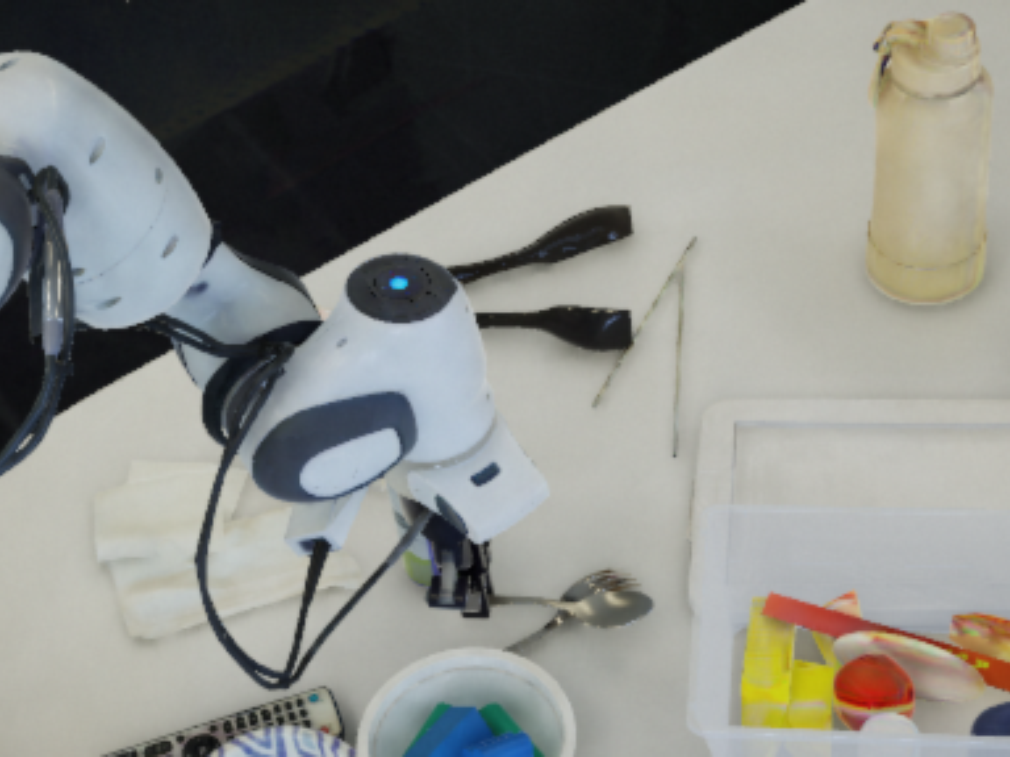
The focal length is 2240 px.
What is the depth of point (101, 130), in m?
1.22
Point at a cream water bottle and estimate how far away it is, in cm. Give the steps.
Location: (929, 258)
Opposite edges: (873, 181), (988, 187)
Size in the image = √((988 − 873)² + (187 − 181)²) = 115 px
True size ≈ 9.2 cm
Distance = focal length × true size ÷ size in the image = 2240 × 9.2 ÷ 115 = 179.2 cm
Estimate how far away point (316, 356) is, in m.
1.44
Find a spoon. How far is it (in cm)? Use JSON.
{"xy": [611, 608], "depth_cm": 167.7}
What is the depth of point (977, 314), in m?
1.88
